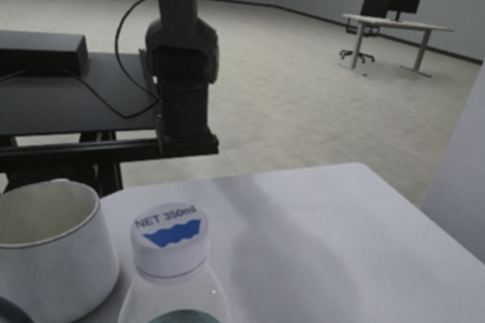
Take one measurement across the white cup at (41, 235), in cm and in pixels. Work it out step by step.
True size ≈ 12.1 cm
Edges: (26, 186), (68, 322)
Apparent size = √((68 − 26)² + (322 − 186)²) = 142 px
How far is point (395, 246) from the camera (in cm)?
39.5
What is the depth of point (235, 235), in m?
0.377
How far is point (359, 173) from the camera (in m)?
0.548
